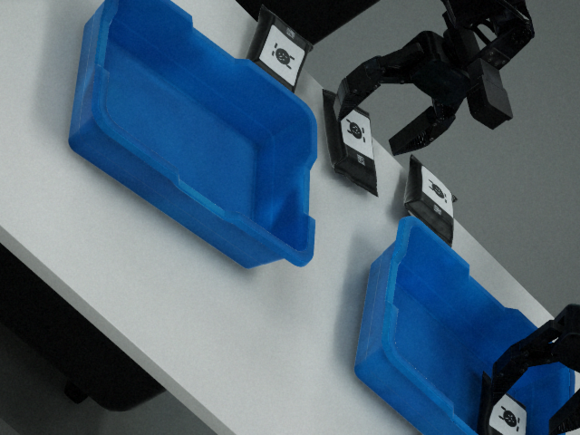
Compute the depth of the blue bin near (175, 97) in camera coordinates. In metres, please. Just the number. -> 2.39
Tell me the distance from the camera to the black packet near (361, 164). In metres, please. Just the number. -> 2.57
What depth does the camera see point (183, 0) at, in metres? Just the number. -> 2.50
